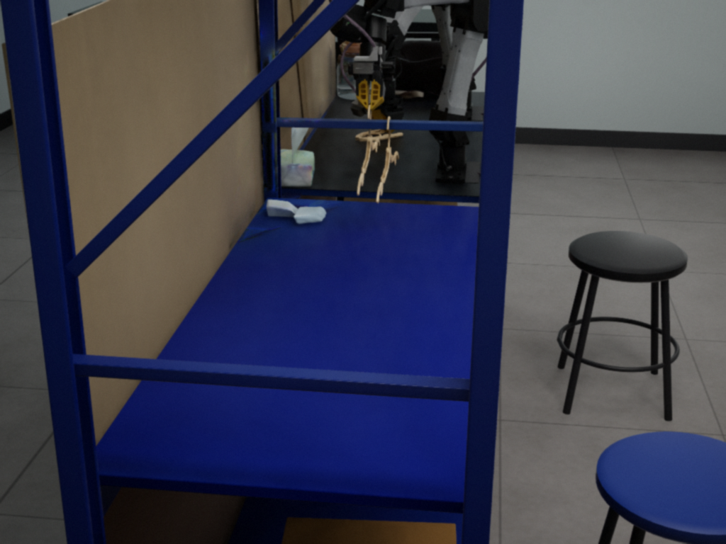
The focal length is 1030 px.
Operator: Which of the spot at pixel (308, 18) and the spot at pixel (166, 503) is the camera farther from? Reply in plain English.
Robot: For the spot at pixel (308, 18) versus the spot at pixel (166, 503), the deeper object is the spot at pixel (308, 18).
Operator: how much further back is the spot at pixel (478, 201) compared to the spot at pixel (120, 280)
Give it in feet. Reply in plain English.
Robot: The distance from the camera to the spot at pixel (478, 201) exceeds that to the spot at pixel (120, 280) by 2.9ft.
Operator: Is the spot at pixel (490, 326) further away from the camera than the beige folding hanger at (394, 158)? True or false?
Robot: False.
Operator: Let me know the depth of the spot at pixel (160, 313). Give it in feet. Reply in plain English.
Robot: The depth at the spot at pixel (160, 313) is 5.4ft.
Operator: What's the range from the camera to the spot at pixel (191, 229), in feet? Reply in plain English.
Robot: The range from the camera to the spot at pixel (191, 229) is 5.9ft.
Operator: Give an estimate of the distance between the beige folding hanger at (394, 158) and the spot at pixel (478, 201). Give it in feet. Reply in plain English.
Robot: Going straight from the beige folding hanger at (394, 158) to the spot at pixel (478, 201) covers 0.7ft.
Operator: What is the direct line distance between the spot at pixel (308, 18) and the spot at pixel (160, 313), in feet? Reply in plain English.
Robot: A string stretched from the spot at pixel (308, 18) to the spot at pixel (160, 313) would measure 2.8ft.
